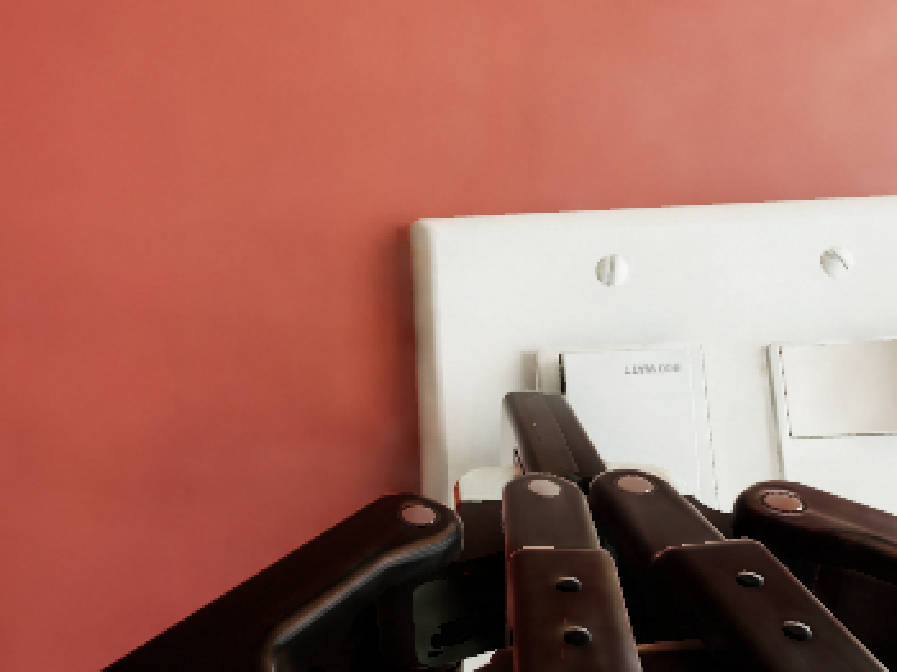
Operator: Compute the displacement from the fingertips to the rocker switch at (816,406) in the end-effector frame.
Robot: Should be 57 millimeters to the right, 4 millimeters up and 6 millimeters forward.
Operator: gripper-frame offset to the spot at pixel (721,198)?
Robot: I'd say 45 millimeters to the right, 40 millimeters up and 36 millimeters forward.
Operator: Gripper frame: the spot at pixel (344,268)'s up/down offset from the tool axis?
Robot: Looks like 26 millimeters up.
Operator: To get my fingers lined up with the spot at pixel (344,268), which way and how far do I move sideways?
Robot: 36 millimeters to the left, approximately.
Operator: How far should I advance the hand so its fingertips are level with the spot at pixel (344,268)?
Robot: Something like 32 millimeters.
